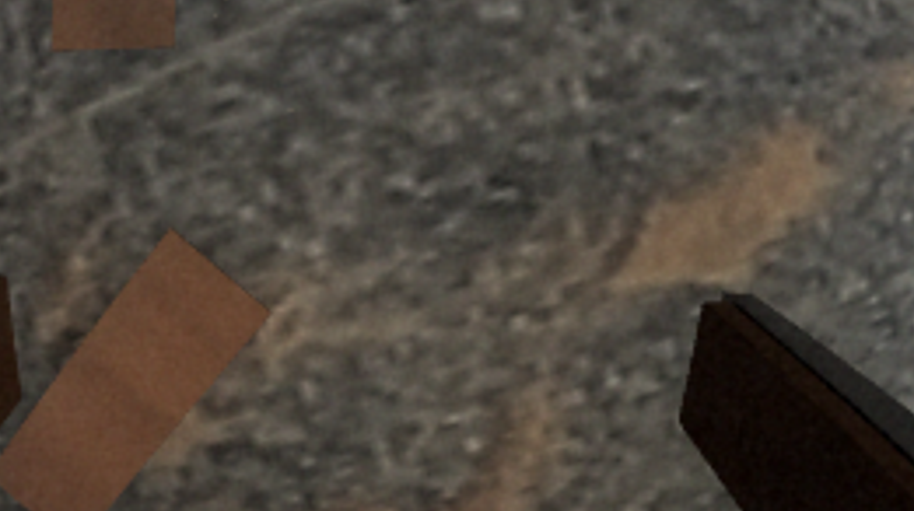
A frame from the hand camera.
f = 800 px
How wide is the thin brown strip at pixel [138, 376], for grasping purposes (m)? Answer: ~0.031 metres
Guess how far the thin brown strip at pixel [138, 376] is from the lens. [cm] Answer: ~18.5 centimetres
